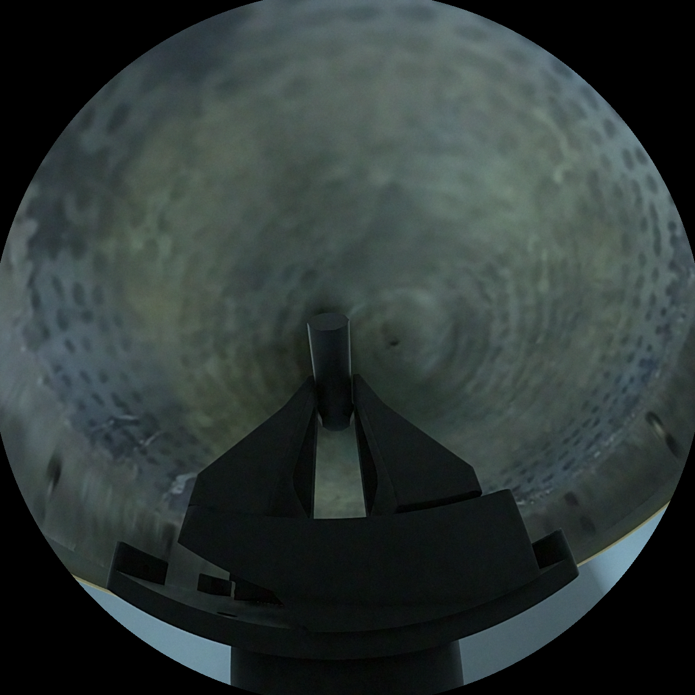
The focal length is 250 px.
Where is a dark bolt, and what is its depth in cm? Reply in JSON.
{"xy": [333, 341], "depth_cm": 8.8}
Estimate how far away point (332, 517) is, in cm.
15.7
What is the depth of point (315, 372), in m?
0.100
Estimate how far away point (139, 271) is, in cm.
6.1
